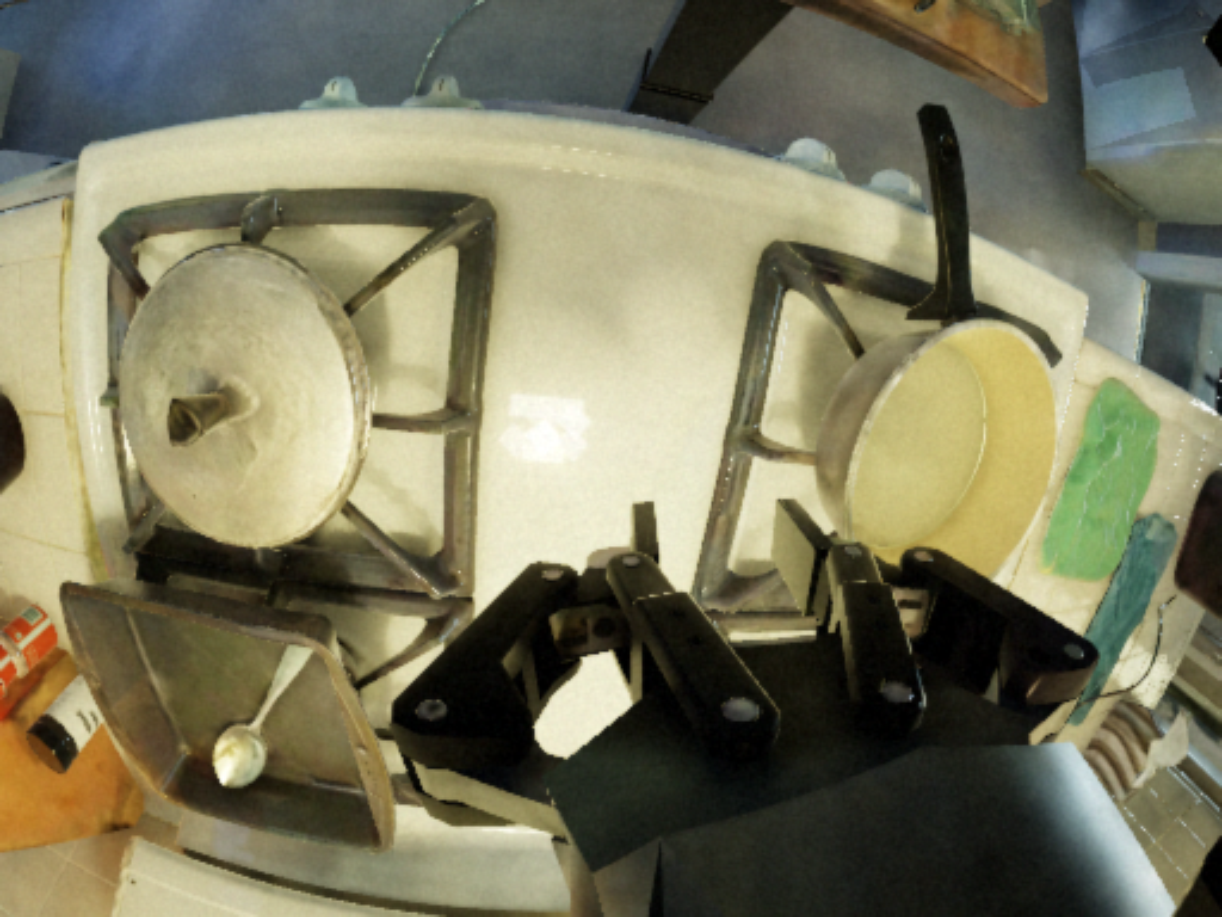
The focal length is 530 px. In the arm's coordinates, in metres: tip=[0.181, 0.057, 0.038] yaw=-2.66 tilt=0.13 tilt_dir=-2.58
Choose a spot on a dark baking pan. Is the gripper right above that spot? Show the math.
Dark baking pan: pixel (187, 660)
Going straight down, the gripper lands at: (642, 427)
Gap right in the image ≈ -0.324 m
Gap up in the image ≈ -0.139 m
Image right, in the arm's axes = (cos(yaw), sin(yaw)) = (cos(-2.66), sin(-2.66)) = (-0.886, -0.463)
Image up, in the arm's axes = (-sin(yaw), cos(yaw)) = (0.463, -0.886)
Move = gap right × image right + gap up × image up = -0.324 × (-0.886, -0.463) + (-0.139) × (0.463, -0.886) = (0.223, 0.273) m
Goal = tip + move = (0.181, 0.057) + (0.223, 0.273) = (0.404, 0.330) m
Distance to move = √(0.223² + 0.273²) = 0.353 m
Lined up (within 0.02 m)? 0.353 ≥ 0.02, so no
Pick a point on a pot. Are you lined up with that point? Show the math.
Pot: pixel (929, 474)
Going straight down, the gripper lands at: (642, 427)
Gap right in the image ≈ 0.181 m
Gap up in the image ≈ -0.030 m
Image right, in the arm's axes = (cos(yaw), sin(yaw)) = (cos(-2.66), sin(-2.66)) = (-0.886, -0.463)
Image up, in the arm's axes = (-sin(yaw), cos(yaw)) = (0.463, -0.886)
Move = gap right × image right + gap up × image up = 0.181 × (-0.886, -0.463) + (-0.030) × (0.463, -0.886) = (-0.174, -0.057) m
Goal = tip + move = (0.181, 0.057) + (-0.174, -0.057) = (0.007, 0.000) m
Distance to move = √((-0.174)² + (-0.057)²) = 0.183 m
Lined up (within 0.02 m)? 0.183 ≥ 0.02, so no
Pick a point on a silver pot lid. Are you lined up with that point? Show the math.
Silver pot lid: pixel (237, 380)
Going straight down, the gripper lands at: (642, 427)
Gap right in the image ≈ -0.201 m
Gap up in the image ≈ 0.049 m
Image right, in the arm's axes = (cos(yaw), sin(yaw)) = (cos(-2.66), sin(-2.66)) = (-0.886, -0.463)
Image up, in the arm's axes = (-sin(yaw), cos(yaw)) = (0.463, -0.886)
Move = gap right × image right + gap up × image up = -0.201 × (-0.886, -0.463) + 0.049 × (0.463, -0.886) = (0.201, 0.050) m
Goal = tip + move = (0.181, 0.057) + (0.201, 0.050) = (0.382, 0.107) m
Distance to move = √(0.201² + 0.050²) = 0.207 m
Lined up (within 0.02 m)? 0.207 ≥ 0.02, so no
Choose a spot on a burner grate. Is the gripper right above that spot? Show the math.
Burner grate: pixel (457, 218)
Going straight down, the gripper lands at: (642, 427)
Gap right in the image ≈ -0.091 m
Gap up in the image ≈ 0.113 m
Image right, in the arm's axes = (cos(yaw), sin(yaw)) = (cos(-2.66), sin(-2.66)) = (-0.886, -0.463)
Image up, in the arm's axes = (-sin(yaw), cos(yaw)) = (0.463, -0.886)
Move = gap right × image right + gap up × image up = -0.091 × (-0.886, -0.463) + 0.113 × (0.463, -0.886) = (0.133, -0.058) m
Goal = tip + move = (0.181, 0.057) + (0.133, -0.058) = (0.314, -0.001) m
Distance to move = √(0.133² + (-0.058)²) = 0.145 m
Lined up (within 0.02 m)? 0.145 ≥ 0.02, so no
